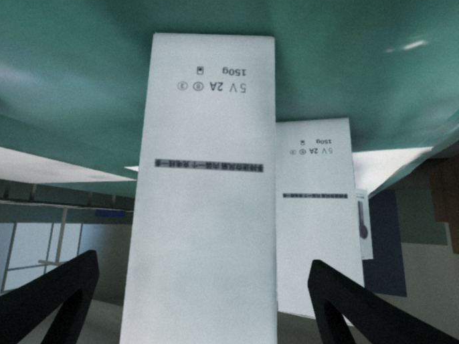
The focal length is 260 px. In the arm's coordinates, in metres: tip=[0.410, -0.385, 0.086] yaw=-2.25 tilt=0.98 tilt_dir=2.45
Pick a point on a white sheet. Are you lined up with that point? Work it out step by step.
White sheet: pixel (375, 162)
Where the gripper would land if lowered vertically: (214, 20)
Offset right in the picture ~ 0.268 m
Offset up in the picture ~ -0.289 m
Picture right, in the arm's axes = (cos(yaw), sin(yaw)) = (cos(-2.25), sin(-2.25)) = (-0.628, -0.778)
Picture up, in the arm's axes = (-sin(yaw), cos(yaw)) = (0.778, -0.628)
Move = offset right * picture right + offset up * picture up = 0.268 * (-0.628, -0.778) + (-0.289) * (0.778, -0.628) = (-0.393, -0.027) m
New position = tip + move = (0.410, -0.385) + (-0.393, -0.027) = (0.017, -0.412) m
Length of the move = sqrt((-0.393)**2 + (-0.027)**2) = 0.394 m
Lined up (within 0.02 m)? 0.394 >= 0.02, so no
